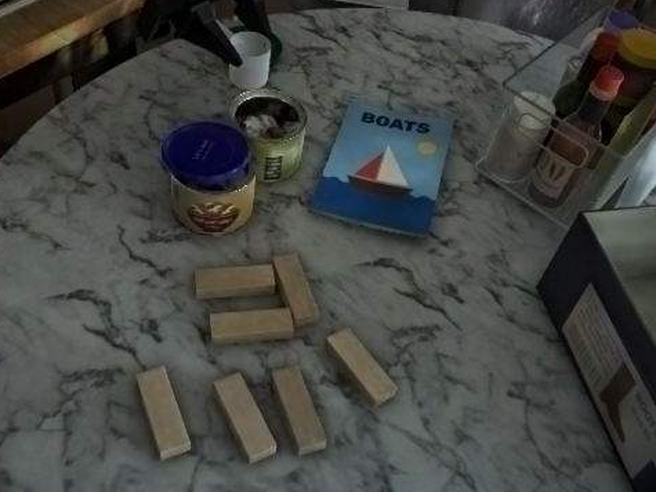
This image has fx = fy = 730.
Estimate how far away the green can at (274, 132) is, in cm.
80.0
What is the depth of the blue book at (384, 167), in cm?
82.7
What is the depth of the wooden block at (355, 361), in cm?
66.8
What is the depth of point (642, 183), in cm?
80.1
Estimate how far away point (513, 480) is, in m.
0.63
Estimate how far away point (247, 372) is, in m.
0.66
